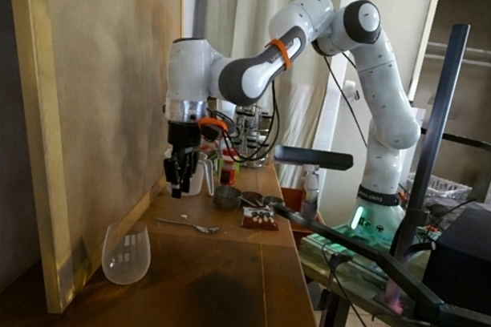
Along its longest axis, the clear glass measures 110 mm.
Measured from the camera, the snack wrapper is 891 mm away.
